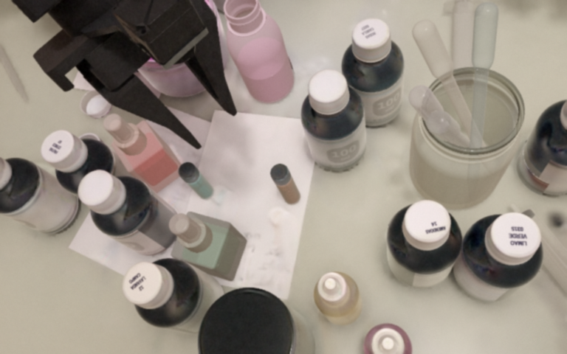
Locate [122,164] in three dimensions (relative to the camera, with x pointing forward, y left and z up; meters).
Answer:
(0.428, 0.135, 0.011)

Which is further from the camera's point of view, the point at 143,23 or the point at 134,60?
the point at 134,60

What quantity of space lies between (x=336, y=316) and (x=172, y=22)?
0.220 meters

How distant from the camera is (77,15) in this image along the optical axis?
0.849 ft

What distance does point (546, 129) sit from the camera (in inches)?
13.42

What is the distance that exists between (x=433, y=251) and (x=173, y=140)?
0.266 meters

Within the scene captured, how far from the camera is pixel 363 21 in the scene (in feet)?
1.205

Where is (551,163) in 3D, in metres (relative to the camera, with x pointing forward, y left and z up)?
(0.349, -0.185, 0.009)

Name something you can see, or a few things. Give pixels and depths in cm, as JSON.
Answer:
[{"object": "pipette", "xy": [441, 119], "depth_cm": 27.5}, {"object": "small amber vial", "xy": [290, 196], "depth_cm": 41.2}]

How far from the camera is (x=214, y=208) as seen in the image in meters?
0.442

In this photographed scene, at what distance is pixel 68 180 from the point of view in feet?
1.297

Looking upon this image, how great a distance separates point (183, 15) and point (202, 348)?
20.0cm

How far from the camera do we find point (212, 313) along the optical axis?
31.6 cm

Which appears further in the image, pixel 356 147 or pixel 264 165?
pixel 264 165

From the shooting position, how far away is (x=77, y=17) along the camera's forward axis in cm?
25.9

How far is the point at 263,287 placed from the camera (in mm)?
409

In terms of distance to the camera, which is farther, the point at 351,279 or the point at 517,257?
the point at 351,279

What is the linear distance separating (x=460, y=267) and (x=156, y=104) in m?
0.228
